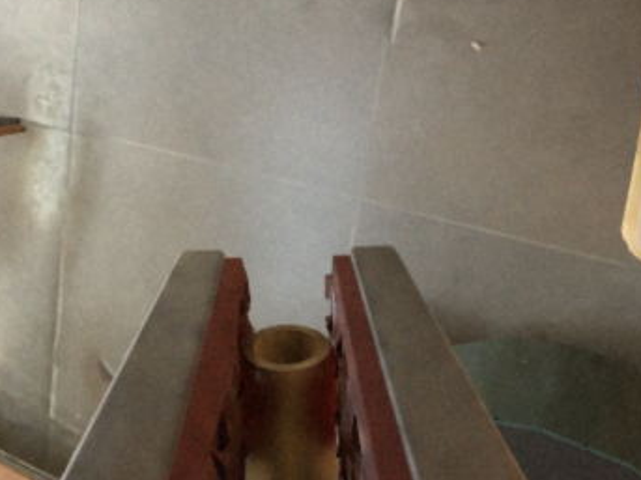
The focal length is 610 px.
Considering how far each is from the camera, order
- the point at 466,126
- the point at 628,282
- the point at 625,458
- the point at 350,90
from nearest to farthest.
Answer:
the point at 625,458, the point at 628,282, the point at 466,126, the point at 350,90

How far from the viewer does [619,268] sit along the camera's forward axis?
0.706 metres

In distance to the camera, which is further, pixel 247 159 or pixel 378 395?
pixel 247 159

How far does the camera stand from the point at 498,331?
781mm

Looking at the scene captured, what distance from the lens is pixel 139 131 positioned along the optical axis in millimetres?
993

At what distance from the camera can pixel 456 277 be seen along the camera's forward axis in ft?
2.601

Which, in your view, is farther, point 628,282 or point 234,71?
point 234,71

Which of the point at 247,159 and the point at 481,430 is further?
the point at 247,159

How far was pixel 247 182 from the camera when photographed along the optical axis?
91.2cm

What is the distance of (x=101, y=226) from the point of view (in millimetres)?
1068

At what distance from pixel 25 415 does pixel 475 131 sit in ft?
3.465

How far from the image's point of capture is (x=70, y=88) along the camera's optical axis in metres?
1.050

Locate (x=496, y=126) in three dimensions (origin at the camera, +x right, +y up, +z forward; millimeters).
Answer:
(210, 137, 738)

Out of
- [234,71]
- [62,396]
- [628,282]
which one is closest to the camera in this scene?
[628,282]

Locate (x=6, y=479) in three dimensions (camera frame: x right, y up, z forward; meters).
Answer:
(-0.588, -0.446, 1.158)

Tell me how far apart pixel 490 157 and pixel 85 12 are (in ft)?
2.357

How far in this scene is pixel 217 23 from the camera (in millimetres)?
889

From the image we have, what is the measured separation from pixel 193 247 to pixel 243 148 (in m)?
0.189

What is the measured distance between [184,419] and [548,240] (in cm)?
74.5

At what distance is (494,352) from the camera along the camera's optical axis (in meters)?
0.673

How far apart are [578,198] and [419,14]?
29.2cm

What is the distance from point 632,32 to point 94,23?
0.805 m

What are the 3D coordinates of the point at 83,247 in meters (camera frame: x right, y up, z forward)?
(-0.430, -0.013, 1.098)
